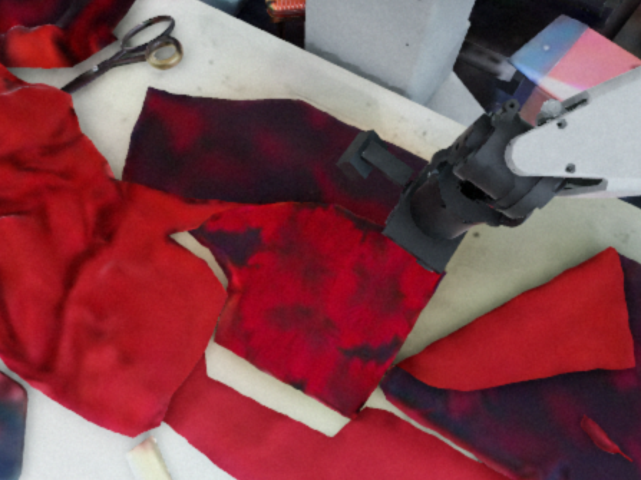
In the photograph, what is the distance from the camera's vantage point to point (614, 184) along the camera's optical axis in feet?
1.297

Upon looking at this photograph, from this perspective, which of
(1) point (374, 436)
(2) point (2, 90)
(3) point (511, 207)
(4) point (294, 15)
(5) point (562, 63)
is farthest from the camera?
(4) point (294, 15)

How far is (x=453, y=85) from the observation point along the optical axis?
129.2cm

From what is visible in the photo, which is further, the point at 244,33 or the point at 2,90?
the point at 244,33

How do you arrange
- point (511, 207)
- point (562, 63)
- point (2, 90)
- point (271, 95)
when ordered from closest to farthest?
point (511, 207)
point (2, 90)
point (271, 95)
point (562, 63)

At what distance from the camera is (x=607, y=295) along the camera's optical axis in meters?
0.682

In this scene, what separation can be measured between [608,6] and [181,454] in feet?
6.673

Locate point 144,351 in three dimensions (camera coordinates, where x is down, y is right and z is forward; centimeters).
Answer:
(12.6, -19.8, 62.6)

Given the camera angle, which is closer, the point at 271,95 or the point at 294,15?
the point at 271,95

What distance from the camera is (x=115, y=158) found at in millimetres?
739

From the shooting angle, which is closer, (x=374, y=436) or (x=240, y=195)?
(x=374, y=436)

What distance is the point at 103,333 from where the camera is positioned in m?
0.646

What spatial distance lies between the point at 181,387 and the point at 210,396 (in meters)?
0.034

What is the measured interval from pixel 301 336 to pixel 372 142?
230 millimetres

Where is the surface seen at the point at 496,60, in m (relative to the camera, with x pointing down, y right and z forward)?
(-0.542, 0.528, 1.784)

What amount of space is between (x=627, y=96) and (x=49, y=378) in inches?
23.28

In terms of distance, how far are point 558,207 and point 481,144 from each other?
0.372 m

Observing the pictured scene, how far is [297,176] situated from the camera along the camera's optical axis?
73.6cm

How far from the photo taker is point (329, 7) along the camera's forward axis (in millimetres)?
757

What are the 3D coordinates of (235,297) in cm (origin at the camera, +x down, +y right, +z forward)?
(6.8, -10.1, 67.4)

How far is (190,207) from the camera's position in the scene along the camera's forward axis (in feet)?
2.329

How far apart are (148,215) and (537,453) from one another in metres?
0.517

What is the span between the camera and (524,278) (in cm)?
70.3
